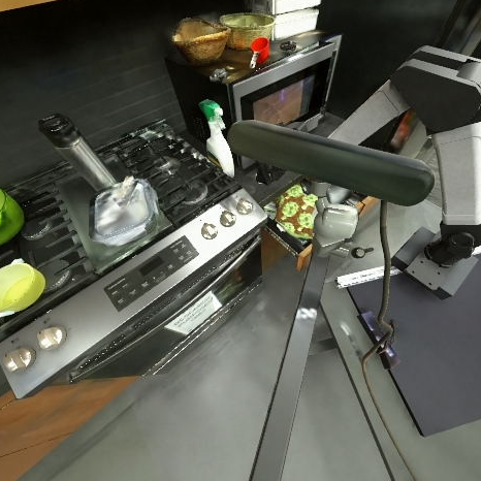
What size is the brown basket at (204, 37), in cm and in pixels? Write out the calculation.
Physical span ≈ 16.9 cm
Edge pixels: (172, 34), (222, 50)
Apparent span = √((222 − 172)² + (50 − 34)²) = 52 px
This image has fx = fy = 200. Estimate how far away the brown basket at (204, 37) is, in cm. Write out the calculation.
Depth = focal length × physical span ÷ apparent span = 200 × 16.9 ÷ 52 = 65.0 cm
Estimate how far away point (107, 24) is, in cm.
66.6
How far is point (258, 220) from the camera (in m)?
0.657
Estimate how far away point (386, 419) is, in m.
0.413
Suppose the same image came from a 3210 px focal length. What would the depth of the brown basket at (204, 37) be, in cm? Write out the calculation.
Depth = focal length × physical span ÷ apparent span = 3210 × 16.9 ÷ 52 = 1043.2 cm
